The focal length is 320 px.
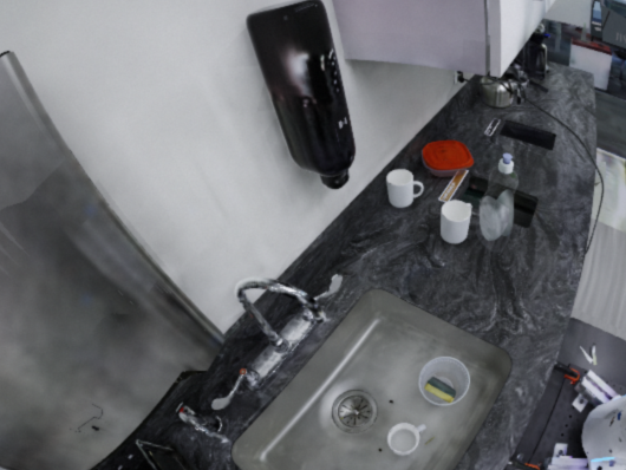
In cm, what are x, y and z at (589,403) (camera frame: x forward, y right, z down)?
(47.5, 64.7, 40.3)

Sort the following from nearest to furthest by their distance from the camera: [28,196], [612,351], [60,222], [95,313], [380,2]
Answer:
1. [28,196]
2. [60,222]
3. [95,313]
4. [380,2]
5. [612,351]

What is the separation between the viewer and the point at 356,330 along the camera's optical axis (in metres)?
0.794

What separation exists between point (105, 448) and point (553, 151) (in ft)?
4.590

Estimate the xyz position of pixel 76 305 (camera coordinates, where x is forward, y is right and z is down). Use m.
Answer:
(0.203, -0.190, 0.057)

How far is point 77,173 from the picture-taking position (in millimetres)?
191

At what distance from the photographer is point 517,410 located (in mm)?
466

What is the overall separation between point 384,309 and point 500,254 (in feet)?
1.106

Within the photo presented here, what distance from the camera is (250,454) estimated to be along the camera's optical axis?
62.4 cm

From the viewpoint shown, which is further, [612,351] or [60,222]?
[612,351]

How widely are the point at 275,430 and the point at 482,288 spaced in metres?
0.603

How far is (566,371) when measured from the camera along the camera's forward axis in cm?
53.7

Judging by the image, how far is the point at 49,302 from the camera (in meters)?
0.182

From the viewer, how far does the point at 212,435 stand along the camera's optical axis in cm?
46.2

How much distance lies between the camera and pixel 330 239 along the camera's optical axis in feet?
2.593

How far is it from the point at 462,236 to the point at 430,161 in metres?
0.313

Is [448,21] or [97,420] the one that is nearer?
[97,420]

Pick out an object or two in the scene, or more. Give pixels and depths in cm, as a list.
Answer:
- clear plastic bottle [495,233]: 66.9 cm
- white mug [400,435]: 61.6 cm
- tap spout [252,309]: 55.9 cm
